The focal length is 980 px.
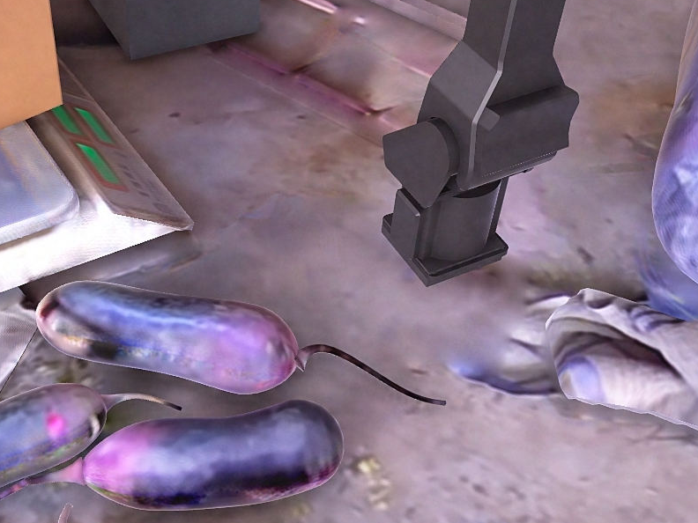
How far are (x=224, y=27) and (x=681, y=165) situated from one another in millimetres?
491

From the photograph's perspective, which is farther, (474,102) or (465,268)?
(465,268)

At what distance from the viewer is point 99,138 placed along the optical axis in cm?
81.2

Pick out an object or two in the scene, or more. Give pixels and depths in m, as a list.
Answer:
- purple vegetable [230, 342]: 0.661 m
- grey striped cloth [660, 352]: 0.696 m

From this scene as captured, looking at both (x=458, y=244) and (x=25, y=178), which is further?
(x=25, y=178)

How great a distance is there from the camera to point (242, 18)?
3.297 ft

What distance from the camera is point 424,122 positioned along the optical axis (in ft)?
1.862

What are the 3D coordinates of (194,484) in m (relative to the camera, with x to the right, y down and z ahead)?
(-0.093, 0.135, 0.597)

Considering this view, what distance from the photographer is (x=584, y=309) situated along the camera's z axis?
0.726 meters

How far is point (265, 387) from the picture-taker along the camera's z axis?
0.674 metres

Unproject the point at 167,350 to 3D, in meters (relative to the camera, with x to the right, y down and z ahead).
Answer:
(-0.123, 0.060, 0.666)

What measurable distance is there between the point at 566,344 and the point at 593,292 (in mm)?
63

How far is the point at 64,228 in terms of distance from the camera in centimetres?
70.0

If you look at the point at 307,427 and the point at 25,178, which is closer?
the point at 307,427

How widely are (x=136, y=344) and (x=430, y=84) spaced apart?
0.884 ft

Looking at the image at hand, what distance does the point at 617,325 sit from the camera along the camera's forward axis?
71.1cm

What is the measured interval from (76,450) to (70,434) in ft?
0.045

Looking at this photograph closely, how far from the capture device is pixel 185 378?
26.77 inches
